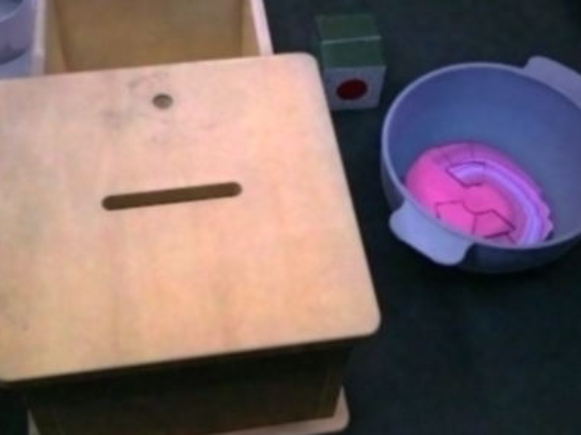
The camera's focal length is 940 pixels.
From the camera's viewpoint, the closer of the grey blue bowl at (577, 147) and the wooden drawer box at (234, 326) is the wooden drawer box.
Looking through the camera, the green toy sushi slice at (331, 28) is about 55.4cm away.
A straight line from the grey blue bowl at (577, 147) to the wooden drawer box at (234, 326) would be 25.6cm long.
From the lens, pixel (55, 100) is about 41.6cm away.
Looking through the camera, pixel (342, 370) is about 40.4cm away.
